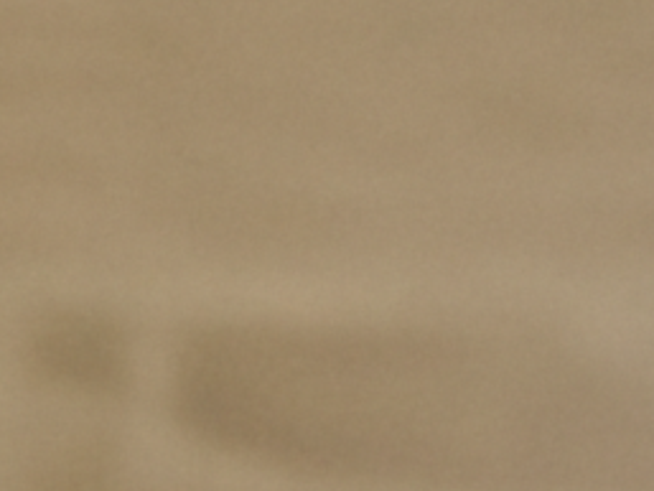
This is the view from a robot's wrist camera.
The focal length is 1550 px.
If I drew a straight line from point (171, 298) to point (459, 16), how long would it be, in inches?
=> 0.7 inches
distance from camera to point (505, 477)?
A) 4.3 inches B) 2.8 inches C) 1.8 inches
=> B)
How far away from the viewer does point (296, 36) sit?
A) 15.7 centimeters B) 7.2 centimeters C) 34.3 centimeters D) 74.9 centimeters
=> B)
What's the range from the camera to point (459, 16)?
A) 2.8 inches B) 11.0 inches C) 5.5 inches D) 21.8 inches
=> A)
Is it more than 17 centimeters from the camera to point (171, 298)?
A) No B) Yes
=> A)
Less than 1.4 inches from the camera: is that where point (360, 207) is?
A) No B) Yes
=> A)
